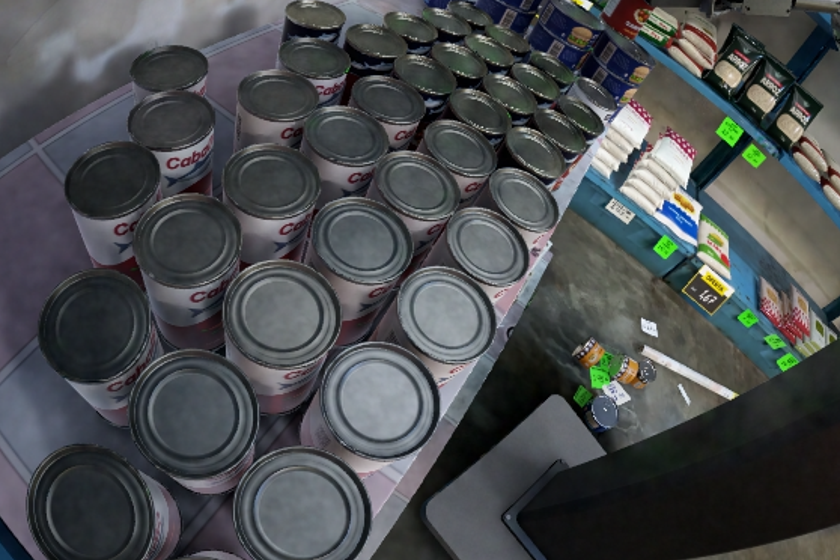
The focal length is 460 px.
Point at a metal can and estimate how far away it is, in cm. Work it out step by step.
Location: (505, 255)
Edges: (442, 233), (525, 274)
Apparent size = sqrt((525 - 442)^2 + (274 - 233)^2) = 93 px
Physical size: about 5.5 cm
Depth = focal length * physical size / apparent size = 460 * 5.5 / 93 = 27.2 cm
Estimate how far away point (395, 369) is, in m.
0.21
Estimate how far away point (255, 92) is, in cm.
28.2
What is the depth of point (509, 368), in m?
1.03
